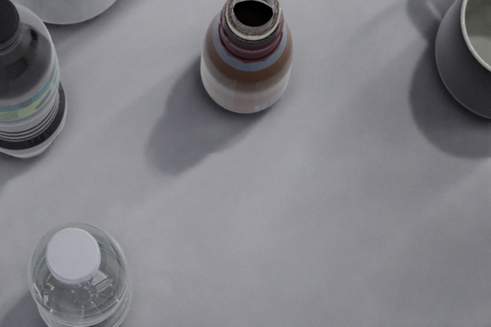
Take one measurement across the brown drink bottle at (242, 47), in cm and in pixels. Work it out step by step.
Actual span: about 5.9 cm
Edges: (201, 45), (294, 51)
Span in pixels = sqrt((294 - 201)^2 + (51 - 45)^2) = 93 px
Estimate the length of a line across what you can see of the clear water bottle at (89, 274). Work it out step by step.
Actual span: about 6.1 cm
Edges: (27, 274), (128, 274)
Span in pixels = 128 - 27 = 101 px
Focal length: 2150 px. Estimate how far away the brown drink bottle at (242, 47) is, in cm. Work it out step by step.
Distance = focal length * actual span / span in pixels = 2150 * 5.9 / 93 = 136.4 cm
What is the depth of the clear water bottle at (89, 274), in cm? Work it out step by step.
Distance = focal length * actual span / span in pixels = 2150 * 6.1 / 101 = 129.9 cm
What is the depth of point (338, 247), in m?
1.41
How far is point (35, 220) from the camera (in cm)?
141.1
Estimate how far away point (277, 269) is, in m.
1.40
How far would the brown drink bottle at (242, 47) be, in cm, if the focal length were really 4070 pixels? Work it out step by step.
Distance = focal length * actual span / span in pixels = 4070 * 5.9 / 93 = 258.2 cm
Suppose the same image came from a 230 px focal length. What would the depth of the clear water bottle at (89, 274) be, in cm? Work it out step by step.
Distance = focal length * actual span / span in pixels = 230 * 6.1 / 101 = 13.9 cm
